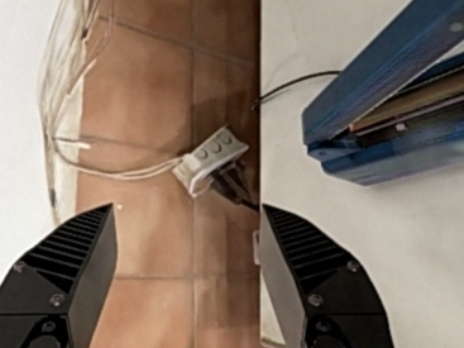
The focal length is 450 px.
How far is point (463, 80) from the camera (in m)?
0.31
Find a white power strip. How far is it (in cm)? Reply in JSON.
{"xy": [225, 149], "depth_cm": 70.7}
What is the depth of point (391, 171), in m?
0.41
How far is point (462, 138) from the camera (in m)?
0.33
